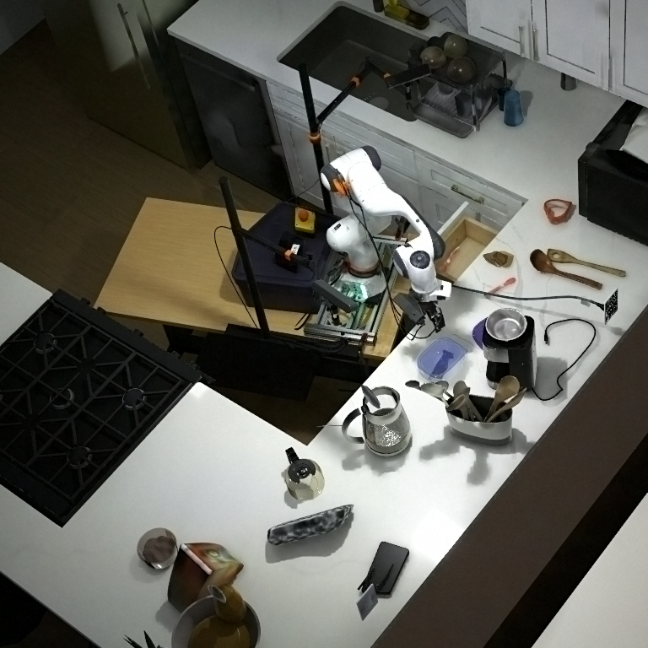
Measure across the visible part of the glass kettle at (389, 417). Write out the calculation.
Real span ≈ 15.0 cm
Endpoints: (362, 420), (406, 416)
Span in the image = √((406 - 362)² + (420 - 416)²) = 44 px
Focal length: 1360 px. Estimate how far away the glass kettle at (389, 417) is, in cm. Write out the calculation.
Distance = focal length · real span / span in the image = 1360 · 15.0 / 44 = 463.6 cm
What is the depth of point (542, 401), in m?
4.64
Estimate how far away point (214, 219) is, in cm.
562.8
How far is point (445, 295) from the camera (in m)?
4.55
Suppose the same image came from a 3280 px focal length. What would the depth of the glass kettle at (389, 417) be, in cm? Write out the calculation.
Distance = focal length · real span / span in the image = 3280 · 15.0 / 44 = 1118.2 cm
